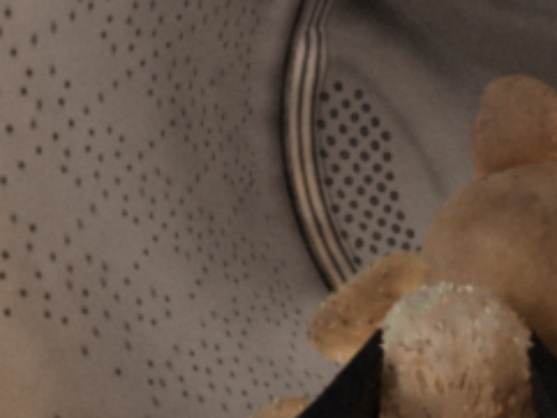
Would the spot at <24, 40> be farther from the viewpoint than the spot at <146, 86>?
No.
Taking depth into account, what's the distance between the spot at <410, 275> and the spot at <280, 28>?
About 30.6cm.
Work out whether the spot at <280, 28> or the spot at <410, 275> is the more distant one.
The spot at <280, 28>.
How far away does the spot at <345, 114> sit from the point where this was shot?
About 39.3cm.
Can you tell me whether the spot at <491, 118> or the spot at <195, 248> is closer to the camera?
The spot at <491, 118>.
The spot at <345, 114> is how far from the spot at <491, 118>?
About 22.8cm.
